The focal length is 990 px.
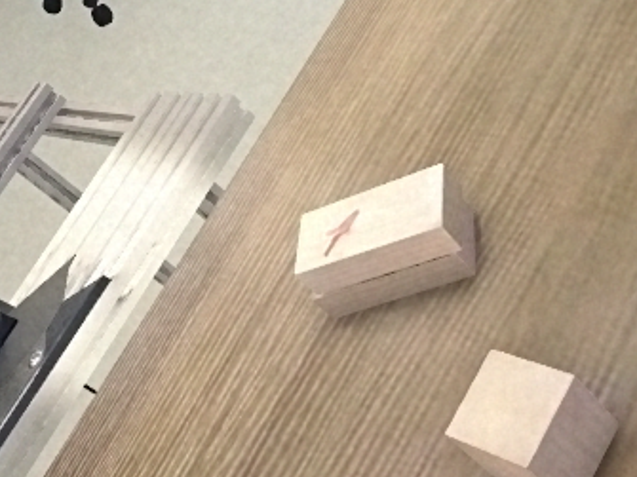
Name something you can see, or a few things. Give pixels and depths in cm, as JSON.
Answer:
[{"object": "flat wooden block", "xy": [373, 287], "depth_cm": 36.1}]

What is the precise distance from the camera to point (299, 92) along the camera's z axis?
48.4cm

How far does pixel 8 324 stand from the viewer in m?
0.50

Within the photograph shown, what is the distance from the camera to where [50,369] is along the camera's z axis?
465 mm

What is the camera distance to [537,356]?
31.7 cm

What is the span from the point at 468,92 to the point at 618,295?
128mm

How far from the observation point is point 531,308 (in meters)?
0.33

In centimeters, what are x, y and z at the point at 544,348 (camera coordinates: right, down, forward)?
(7.1, 3.5, 31.7)

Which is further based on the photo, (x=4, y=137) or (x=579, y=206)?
(x=4, y=137)

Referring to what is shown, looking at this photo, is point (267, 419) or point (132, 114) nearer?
point (267, 419)

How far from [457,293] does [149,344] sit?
15.6 cm

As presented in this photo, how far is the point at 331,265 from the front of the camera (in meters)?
0.35

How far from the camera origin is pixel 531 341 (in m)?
0.32

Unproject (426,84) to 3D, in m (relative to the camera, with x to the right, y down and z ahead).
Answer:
(0.046, -0.066, 0.428)

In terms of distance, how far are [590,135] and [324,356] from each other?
12.5 cm

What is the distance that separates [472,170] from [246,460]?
139mm

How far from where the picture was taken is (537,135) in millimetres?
372

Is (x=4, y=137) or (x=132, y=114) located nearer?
(x=132, y=114)
